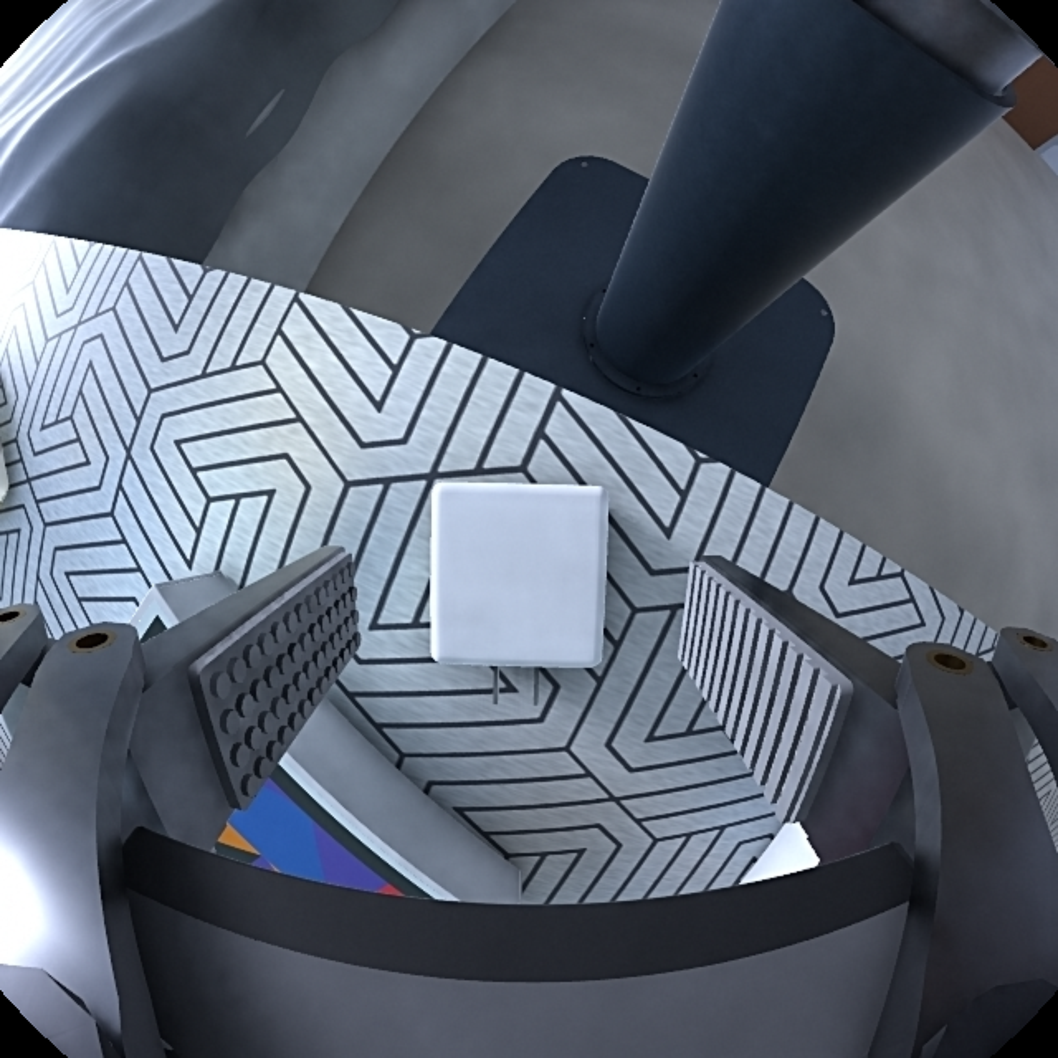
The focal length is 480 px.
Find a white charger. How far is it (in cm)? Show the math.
Location: (531, 609)
Endpoints: (519, 484), (519, 666)
Apparent size = 666 - 484 = 182 px
Real size ≈ 5.1 cm
Depth = focal length · real size / apparent size = 480 · 5.1 / 182 = 13.5 cm
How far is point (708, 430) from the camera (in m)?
0.640
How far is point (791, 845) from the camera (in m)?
0.154
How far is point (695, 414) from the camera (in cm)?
63.9
